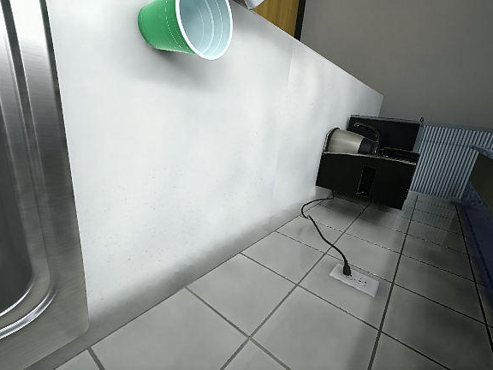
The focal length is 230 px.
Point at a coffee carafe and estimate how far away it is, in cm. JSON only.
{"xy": [347, 142], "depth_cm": 103.2}
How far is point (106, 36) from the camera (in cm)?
31.5
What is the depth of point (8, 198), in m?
0.32
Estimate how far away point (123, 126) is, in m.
0.36
